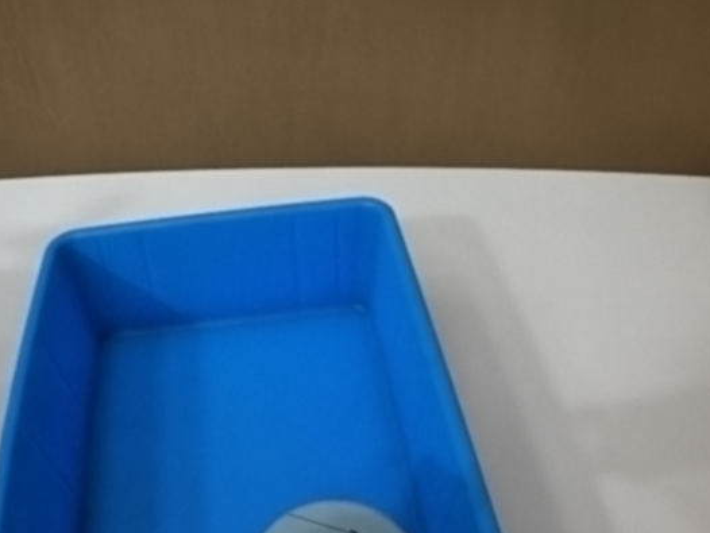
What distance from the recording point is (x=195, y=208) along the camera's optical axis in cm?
45.4

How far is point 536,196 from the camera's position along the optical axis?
18.28 inches

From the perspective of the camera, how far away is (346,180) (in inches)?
18.80

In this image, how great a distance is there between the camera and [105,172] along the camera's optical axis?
49.1 centimetres

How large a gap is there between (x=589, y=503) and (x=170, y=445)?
0.196 metres

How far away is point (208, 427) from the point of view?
315 millimetres

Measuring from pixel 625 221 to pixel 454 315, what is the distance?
0.517ft

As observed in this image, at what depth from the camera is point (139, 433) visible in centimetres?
31.1

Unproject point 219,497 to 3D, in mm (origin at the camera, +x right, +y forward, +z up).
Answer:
(-60, 286, -102)

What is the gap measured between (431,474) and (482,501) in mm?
49

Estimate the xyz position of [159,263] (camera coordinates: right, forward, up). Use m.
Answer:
(-0.100, 0.339, 0.002)

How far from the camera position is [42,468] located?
0.248 m

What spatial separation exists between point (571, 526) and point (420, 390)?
95 mm

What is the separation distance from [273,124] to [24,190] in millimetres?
198

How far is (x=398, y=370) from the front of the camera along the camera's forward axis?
1.014 feet

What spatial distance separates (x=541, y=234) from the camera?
432 millimetres

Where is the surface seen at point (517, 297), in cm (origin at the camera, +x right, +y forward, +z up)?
(9.4, 38.8, -1.8)
